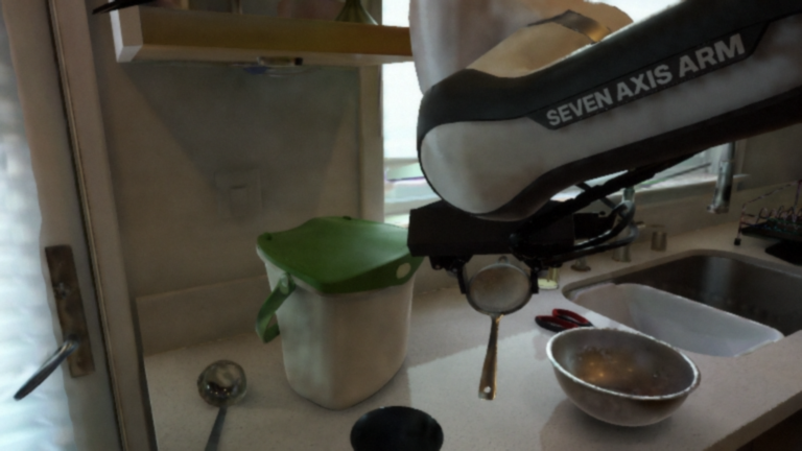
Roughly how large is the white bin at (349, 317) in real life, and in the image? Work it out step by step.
Physical span: about 30.7 cm
Edge pixels: (313, 402), (346, 216)
Span in the image = sqrt((346 - 313)^2 + (402 - 216)^2) = 189 px
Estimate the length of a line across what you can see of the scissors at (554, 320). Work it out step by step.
Physical span: about 9.7 cm
Edge pixels: (536, 324), (582, 316)
Span in the image = sqrt((582 - 536)^2 + (324 - 316)^2) = 47 px
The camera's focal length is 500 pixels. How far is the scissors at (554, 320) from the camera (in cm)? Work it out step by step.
Distance from the camera = focal length * physical span / span in the image = 500 * 9.7 / 47 = 103.2 cm
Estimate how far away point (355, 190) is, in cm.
102.7
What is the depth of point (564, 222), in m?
0.393
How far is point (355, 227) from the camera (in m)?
0.824
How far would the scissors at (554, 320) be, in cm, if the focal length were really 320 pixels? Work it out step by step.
Distance from the camera = focal length * physical span / span in the image = 320 * 9.7 / 47 = 66.0 cm
